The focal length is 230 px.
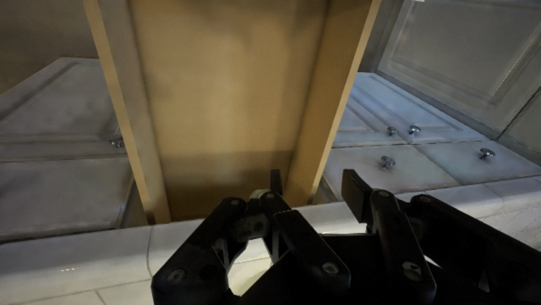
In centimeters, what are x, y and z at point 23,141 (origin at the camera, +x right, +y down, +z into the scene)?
(-46.6, -2.0, 43.5)

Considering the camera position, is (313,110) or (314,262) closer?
(314,262)

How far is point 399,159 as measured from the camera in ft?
1.761

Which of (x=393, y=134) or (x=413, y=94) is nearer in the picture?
(x=393, y=134)

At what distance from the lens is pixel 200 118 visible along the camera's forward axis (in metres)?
0.384

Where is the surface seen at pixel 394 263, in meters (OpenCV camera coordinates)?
(0.039, 0.035, 0.073)

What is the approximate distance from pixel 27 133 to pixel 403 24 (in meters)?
1.284

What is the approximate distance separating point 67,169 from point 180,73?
25.5 centimetres

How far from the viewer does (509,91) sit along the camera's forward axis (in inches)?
26.18

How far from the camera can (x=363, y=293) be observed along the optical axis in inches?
2.76

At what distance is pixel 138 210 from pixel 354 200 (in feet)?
1.227

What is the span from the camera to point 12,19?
790mm

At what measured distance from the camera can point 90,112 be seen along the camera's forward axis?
0.536 m

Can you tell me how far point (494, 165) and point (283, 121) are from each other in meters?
0.554

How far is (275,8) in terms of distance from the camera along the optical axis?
31.6 centimetres

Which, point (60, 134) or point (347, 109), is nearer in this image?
point (60, 134)

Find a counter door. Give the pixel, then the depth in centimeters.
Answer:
[417,119], 74.3 centimeters

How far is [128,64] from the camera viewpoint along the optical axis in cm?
26.5
